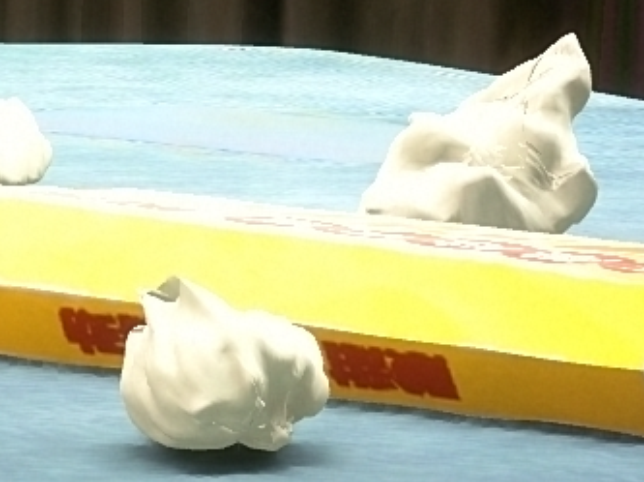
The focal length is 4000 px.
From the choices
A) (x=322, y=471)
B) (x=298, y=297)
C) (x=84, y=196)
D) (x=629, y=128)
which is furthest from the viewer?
(x=629, y=128)

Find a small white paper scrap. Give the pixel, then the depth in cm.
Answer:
(215, 368), 56.4 cm

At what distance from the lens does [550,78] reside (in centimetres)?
84.7

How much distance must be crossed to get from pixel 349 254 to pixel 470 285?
0.025m

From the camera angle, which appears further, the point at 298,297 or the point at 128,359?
the point at 298,297

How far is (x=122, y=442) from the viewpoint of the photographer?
1.934 feet

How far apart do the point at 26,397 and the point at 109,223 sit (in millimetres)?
51

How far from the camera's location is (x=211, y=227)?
0.663m

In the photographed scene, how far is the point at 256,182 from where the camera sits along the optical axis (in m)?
0.989

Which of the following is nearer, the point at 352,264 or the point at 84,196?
the point at 352,264

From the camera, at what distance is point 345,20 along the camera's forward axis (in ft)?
5.617

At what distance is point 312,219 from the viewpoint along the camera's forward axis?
695 mm

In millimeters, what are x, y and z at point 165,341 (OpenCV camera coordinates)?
(-22, 14, 572)

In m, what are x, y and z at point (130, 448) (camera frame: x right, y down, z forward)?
(-0.028, 0.030, 0.585)

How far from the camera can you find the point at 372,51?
1.711 metres

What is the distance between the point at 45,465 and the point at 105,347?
92 millimetres

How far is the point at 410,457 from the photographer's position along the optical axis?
1.919 feet

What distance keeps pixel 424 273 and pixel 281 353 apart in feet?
0.242
